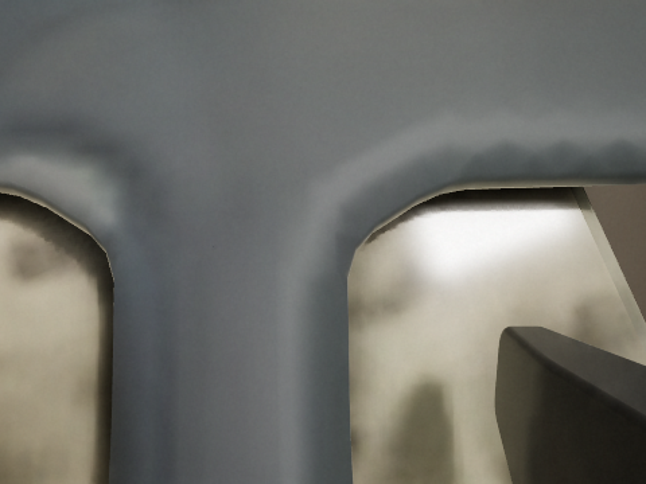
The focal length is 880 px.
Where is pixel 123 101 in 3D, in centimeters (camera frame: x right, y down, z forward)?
(-2.4, -1.7, 10.3)

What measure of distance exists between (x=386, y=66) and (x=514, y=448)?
4.7 cm

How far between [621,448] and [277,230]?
4.7 cm

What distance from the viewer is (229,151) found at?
102mm

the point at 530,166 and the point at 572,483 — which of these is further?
the point at 530,166

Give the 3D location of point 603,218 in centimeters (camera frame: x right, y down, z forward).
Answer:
(28.6, -2.4, 90.7)

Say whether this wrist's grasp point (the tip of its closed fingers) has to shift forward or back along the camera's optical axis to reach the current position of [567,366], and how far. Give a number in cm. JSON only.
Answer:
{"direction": "back", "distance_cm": 1.8}

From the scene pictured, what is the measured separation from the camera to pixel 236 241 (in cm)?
9.9

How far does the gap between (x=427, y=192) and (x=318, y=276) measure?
0.02 metres

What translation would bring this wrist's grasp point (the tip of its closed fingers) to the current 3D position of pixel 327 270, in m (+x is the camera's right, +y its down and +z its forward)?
(0.014, -0.011, 0.005)

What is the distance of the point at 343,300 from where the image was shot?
100 mm

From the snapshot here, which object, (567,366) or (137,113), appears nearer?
(567,366)

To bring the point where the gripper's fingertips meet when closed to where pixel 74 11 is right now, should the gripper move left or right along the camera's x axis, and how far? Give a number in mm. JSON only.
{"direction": "left", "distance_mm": 17}

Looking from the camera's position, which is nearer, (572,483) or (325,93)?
(572,483)

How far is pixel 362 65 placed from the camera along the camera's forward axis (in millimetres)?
107

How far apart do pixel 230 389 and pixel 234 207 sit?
2.1 cm

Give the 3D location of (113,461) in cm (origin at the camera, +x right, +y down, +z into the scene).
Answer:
(-2.3, 2.4, 9.3)

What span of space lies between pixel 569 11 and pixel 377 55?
0.03m

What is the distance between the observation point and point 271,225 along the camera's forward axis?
0.327 feet

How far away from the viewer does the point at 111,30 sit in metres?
0.11

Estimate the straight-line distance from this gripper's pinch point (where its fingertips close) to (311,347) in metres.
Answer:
0.01

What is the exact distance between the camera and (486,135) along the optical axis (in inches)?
4.15

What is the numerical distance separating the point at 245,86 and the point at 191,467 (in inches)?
1.76

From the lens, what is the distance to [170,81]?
0.10 meters

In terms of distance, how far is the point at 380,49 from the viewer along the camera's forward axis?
10.8 cm
